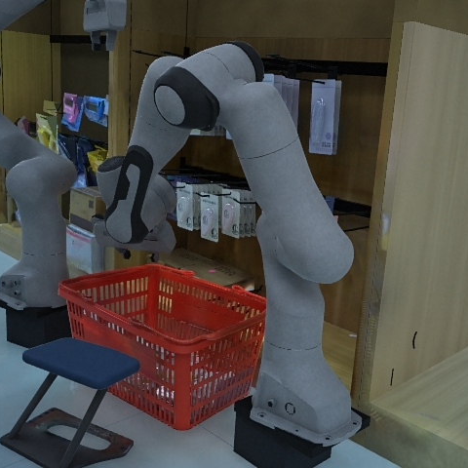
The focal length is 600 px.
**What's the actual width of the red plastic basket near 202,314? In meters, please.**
0.45 metres.

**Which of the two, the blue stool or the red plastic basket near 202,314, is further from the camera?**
The red plastic basket.

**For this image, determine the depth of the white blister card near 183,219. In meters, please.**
1.75 metres.

